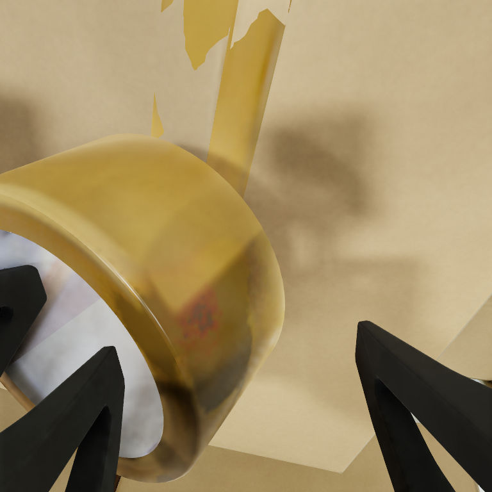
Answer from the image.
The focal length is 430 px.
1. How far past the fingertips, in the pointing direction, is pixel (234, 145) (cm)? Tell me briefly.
8.8 centimeters more.
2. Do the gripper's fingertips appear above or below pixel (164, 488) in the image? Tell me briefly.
The gripper's fingertips appear above pixel (164, 488) in the image.
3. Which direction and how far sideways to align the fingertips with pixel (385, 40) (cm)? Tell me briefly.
5.5 centimeters right, more or less.
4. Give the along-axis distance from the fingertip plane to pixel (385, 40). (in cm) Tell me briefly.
About 7.2 centimeters, forward only.
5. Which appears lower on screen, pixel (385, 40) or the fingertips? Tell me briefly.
In the image, the fingertips appear lower than pixel (385, 40).
